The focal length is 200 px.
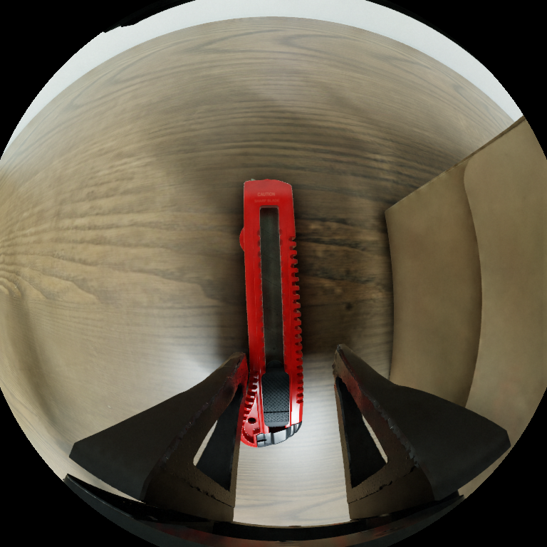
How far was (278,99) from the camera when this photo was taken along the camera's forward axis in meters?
0.104

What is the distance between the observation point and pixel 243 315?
10.0 centimetres

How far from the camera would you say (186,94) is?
4.05 inches

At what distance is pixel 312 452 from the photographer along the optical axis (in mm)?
98

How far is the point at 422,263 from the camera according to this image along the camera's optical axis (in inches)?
2.88

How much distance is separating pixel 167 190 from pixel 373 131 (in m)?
0.139

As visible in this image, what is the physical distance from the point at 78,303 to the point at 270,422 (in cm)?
14.9

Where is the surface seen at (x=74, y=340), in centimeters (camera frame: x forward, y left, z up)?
(9.7, 15.2, -5.1)

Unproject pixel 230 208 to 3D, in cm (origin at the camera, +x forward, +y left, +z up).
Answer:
(10.1, 2.2, 3.4)

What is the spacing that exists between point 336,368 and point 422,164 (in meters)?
0.145

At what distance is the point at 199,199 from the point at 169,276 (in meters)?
0.044

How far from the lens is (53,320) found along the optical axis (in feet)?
0.316

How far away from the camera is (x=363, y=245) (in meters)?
0.102

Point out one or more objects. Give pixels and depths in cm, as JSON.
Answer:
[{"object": "red box cutter", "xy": [274, 359], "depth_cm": 9.2}]

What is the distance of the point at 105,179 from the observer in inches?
3.95
